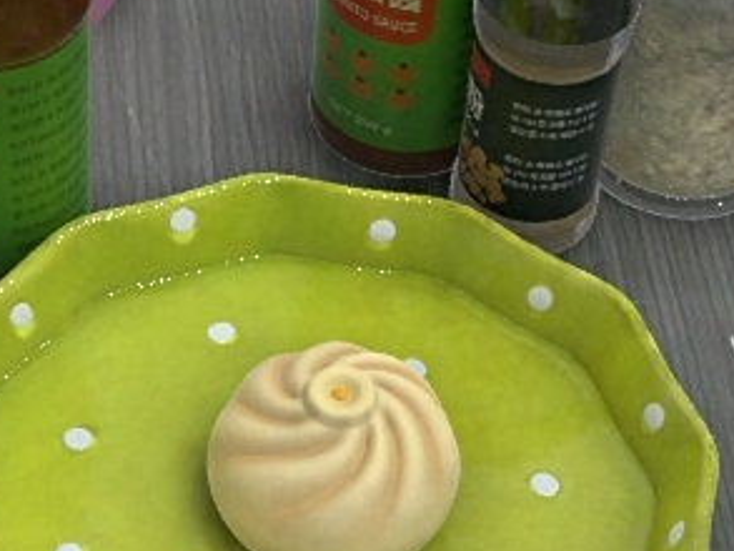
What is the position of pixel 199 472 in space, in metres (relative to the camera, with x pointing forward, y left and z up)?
(0.686, 0.041, -0.048)

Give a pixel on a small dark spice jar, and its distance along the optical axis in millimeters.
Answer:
(527,18), 686 millimeters

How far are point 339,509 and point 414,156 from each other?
14.1 centimetres

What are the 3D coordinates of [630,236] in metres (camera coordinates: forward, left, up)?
(0.760, -0.071, 0.011)

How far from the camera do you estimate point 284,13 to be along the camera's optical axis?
0.810 meters

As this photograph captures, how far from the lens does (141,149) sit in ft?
2.525

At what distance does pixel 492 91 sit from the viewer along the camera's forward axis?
2.341ft

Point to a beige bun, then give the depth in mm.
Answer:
(387, 459), 653 mm

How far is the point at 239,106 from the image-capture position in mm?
783

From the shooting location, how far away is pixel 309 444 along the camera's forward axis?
0.654 meters

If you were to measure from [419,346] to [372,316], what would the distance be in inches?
0.61

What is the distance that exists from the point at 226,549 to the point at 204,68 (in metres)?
0.173

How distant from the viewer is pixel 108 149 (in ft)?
2.522

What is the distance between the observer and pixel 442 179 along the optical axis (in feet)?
2.526

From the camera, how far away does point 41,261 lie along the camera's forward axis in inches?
27.76
